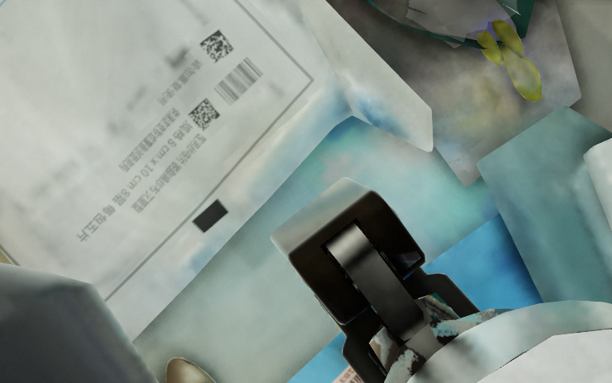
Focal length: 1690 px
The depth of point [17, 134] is 0.509 m.
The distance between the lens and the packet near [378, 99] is 0.507 m.
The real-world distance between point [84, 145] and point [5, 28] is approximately 0.044 m.
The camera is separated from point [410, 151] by 0.544 m.
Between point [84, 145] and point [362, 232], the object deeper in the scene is point [84, 145].
